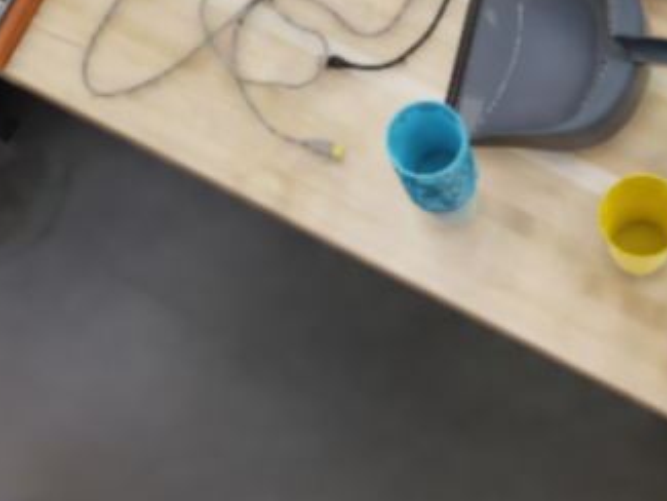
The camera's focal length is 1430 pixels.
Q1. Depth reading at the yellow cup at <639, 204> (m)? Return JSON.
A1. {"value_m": 1.46}

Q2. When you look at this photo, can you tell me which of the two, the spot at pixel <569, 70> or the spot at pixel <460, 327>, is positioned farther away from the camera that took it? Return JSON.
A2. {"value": "spot at pixel <460, 327>"}

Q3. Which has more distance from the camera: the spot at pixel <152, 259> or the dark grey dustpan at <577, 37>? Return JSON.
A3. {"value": "spot at pixel <152, 259>"}

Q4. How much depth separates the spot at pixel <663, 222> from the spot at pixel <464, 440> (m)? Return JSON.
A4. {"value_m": 0.98}

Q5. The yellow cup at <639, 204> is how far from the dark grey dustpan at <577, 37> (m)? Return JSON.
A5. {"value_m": 0.22}

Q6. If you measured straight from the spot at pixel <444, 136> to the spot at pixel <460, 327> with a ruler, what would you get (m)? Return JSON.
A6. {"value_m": 1.13}

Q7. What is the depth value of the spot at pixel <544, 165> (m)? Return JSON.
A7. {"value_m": 1.54}

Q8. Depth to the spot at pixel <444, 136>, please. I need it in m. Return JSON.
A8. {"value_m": 1.40}

